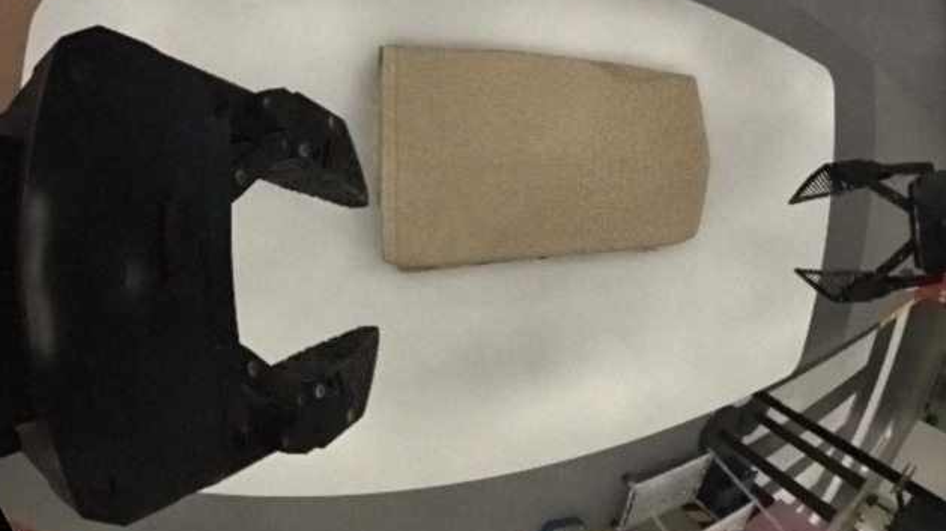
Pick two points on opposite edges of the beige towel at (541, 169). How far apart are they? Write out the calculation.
Physical span ≈ 19.0 cm
Opposite edges: (541, 54), (541, 258)
Span in pixels = 258 - 54 = 204 px
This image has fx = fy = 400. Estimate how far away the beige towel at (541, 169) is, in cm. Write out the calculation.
Distance = focal length * physical span / span in pixels = 400 * 19.0 / 204 = 37.3 cm
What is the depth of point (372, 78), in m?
0.315
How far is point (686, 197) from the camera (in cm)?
40.4
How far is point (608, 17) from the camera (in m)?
0.377
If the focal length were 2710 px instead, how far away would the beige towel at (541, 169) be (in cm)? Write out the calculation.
Distance = focal length * physical span / span in pixels = 2710 * 19.0 / 204 = 252.4 cm
